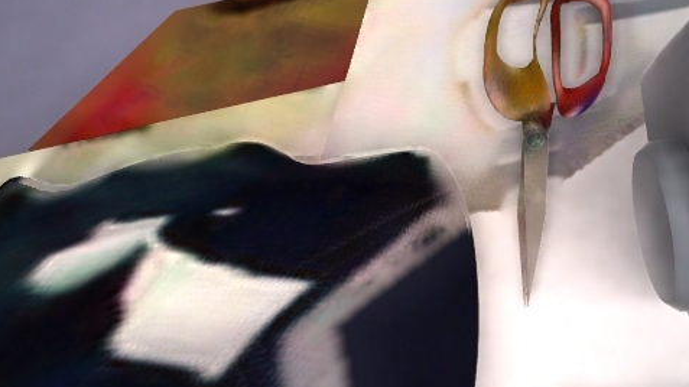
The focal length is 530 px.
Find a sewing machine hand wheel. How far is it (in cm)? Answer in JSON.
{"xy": [679, 198], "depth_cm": 22.0}
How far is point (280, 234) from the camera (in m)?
0.43
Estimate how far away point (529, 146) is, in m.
0.42
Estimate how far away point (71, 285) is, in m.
0.51
